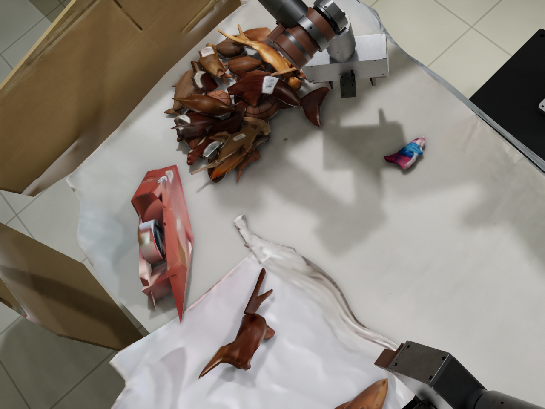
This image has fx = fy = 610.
Input: depth from camera for the carved hammerhead seen at [253, 127]
Report lengths in metres. Tell me briefly.
Output: Depth: 1.223m.
Input: Give me the range from the camera to the carved whale seen at [255, 80]. Report lengths in metres. Tell me briefly.
Output: Looks like 1.226m.
Input: Estimate the distance that separates the carved hammerhead seen at [253, 127] and the carved whale seen at [255, 80]. Report lengths in metres. Tell me briefly.
Output: Somewhere around 0.095m.
Input: What's the depth to the red angular holder seen at [149, 199]? Report lengths in metres. Answer in a sentence.
Output: The depth is 1.172m.
Input: So how much further back is the spot at [321, 380] than the spot at [300, 31], then? Report lengths in metres. Tell me briefly.
Output: 0.184m.
Input: distance camera the spot at [47, 186]
Report lengths in metres. Tell me briefly.
Output: 1.435m, roughly.
Input: Checking: how far is the spot at [221, 79] from my camera right now? Report lengths in metres. Answer in a sentence.
Output: It's roughly 1.297m from the lens.
